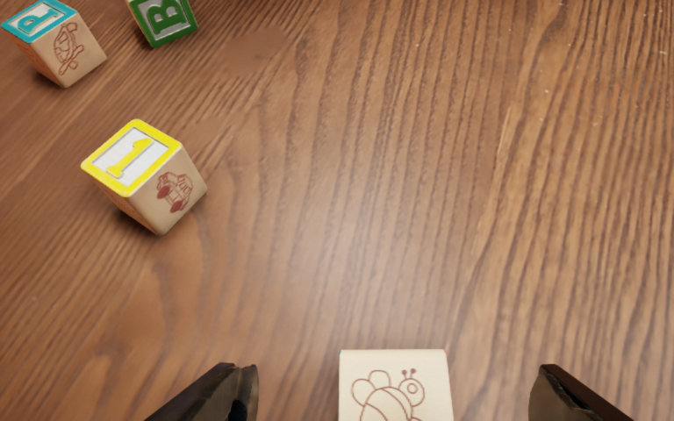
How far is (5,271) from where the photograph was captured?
0.183 m

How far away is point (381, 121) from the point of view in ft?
0.688

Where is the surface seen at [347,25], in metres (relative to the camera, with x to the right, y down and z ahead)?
(0.006, -0.106, 0.250)

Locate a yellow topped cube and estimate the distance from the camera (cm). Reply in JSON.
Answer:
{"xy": [132, 174], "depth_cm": 16.7}

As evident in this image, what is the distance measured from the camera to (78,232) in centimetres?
19.1

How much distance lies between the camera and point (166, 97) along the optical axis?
0.232 m

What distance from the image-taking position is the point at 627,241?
166 mm

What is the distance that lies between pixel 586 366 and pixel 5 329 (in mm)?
213

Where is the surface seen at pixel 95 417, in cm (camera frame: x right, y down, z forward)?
(-8.3, 7.1, 14.9)

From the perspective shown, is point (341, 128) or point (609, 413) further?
point (341, 128)

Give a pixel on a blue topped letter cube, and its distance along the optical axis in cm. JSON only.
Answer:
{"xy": [64, 44], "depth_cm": 22.9}

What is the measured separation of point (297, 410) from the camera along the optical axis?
14.5 centimetres

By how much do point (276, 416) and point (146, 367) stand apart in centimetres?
5.1

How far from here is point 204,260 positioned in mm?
178

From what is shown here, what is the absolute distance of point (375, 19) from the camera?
25.1cm

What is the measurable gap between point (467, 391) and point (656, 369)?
0.203 feet

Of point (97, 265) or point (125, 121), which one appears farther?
point (125, 121)

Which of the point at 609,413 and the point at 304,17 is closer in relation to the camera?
the point at 609,413

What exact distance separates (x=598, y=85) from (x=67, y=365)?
0.258 meters
